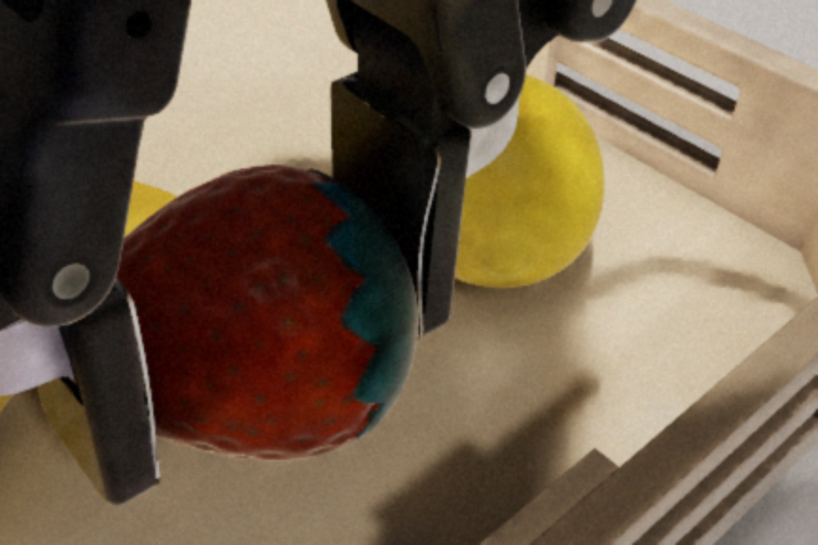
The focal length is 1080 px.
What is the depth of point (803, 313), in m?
0.215
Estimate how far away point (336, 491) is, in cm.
24.4
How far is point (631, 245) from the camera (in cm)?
30.1
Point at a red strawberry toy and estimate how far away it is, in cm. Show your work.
Position in the image: (264, 296)
Opposite edges: (237, 170), (309, 457)
Size in the image = √((309 − 237)² + (457 − 170)²) = 296 px
True size ≈ 4.0 cm
Distance = focal length × true size ÷ size in the image = 1080 × 4.0 ÷ 296 = 14.6 cm
